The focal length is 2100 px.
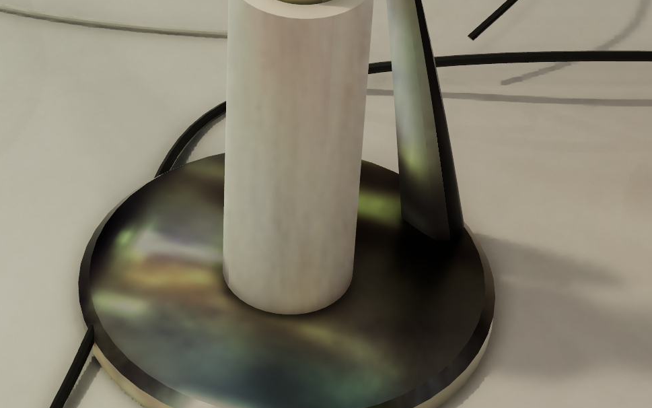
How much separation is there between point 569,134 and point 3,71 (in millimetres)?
288

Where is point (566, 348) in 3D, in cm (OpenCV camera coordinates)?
(10.7, 6.4, 93.5)

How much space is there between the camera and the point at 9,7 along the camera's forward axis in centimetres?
110.4

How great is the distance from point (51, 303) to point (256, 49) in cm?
18.0

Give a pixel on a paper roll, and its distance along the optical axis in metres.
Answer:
[289, 145], 0.857 metres

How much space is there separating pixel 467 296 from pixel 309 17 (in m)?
0.179

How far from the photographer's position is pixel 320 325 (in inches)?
36.07

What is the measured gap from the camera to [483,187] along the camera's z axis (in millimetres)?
1017

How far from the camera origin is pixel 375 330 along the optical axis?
916mm

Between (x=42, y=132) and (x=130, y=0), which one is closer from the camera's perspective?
(x=42, y=132)

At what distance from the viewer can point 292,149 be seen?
2.814 feet

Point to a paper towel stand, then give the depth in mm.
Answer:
[239,355], 900 mm

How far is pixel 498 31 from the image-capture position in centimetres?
111.4

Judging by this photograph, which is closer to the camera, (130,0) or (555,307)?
(555,307)

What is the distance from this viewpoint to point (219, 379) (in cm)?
88.9

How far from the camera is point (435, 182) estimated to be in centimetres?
94.0

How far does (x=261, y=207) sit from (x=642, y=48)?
0.310 metres

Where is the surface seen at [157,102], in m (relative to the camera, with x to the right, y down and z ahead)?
(-0.085, -0.051, 1.055)
